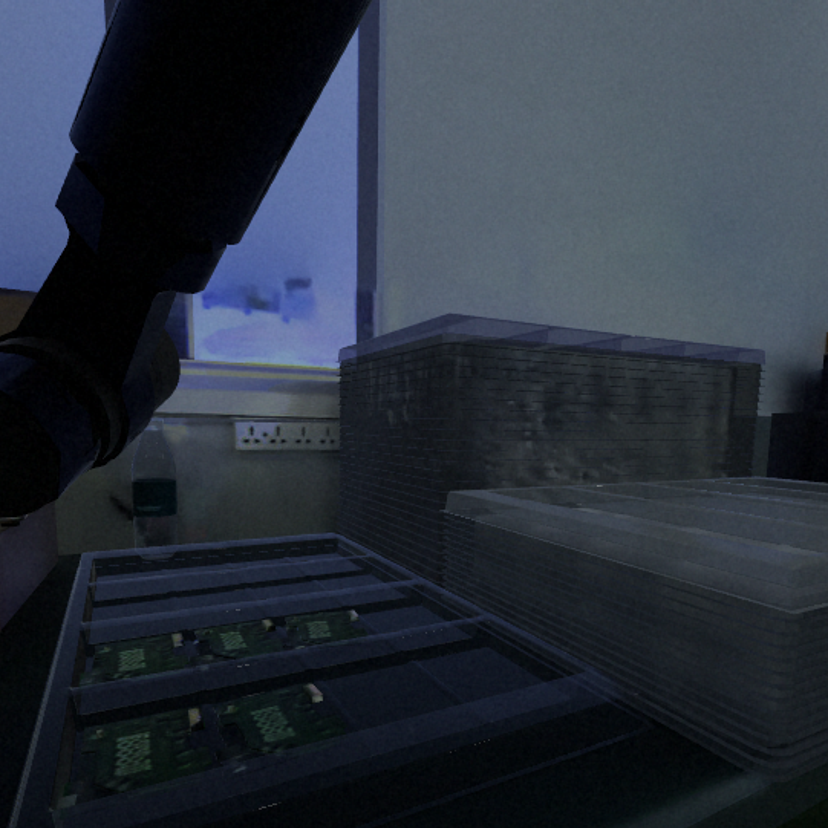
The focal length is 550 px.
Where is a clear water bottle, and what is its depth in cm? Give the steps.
Location: (161, 499)
Endpoints: (152, 430), (156, 546)
Size in the image = √((156 − 152)² + (546 − 430)²) = 116 px
True size ≈ 16.8 cm
Distance = focal length × true size / size in the image = 550 × 16.8 / 116 = 79.7 cm
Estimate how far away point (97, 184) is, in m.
0.22
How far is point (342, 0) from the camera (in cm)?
17.2
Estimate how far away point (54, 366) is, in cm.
22.9
